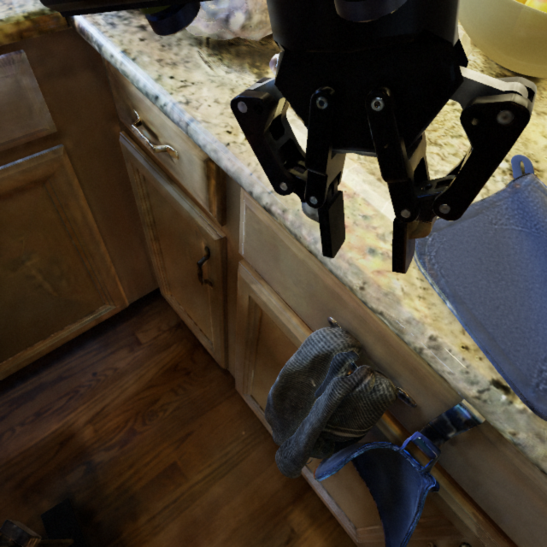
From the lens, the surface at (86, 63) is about 664 mm away.
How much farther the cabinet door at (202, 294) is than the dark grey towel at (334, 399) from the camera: 489 mm.
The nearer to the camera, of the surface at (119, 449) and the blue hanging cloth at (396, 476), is the blue hanging cloth at (396, 476).
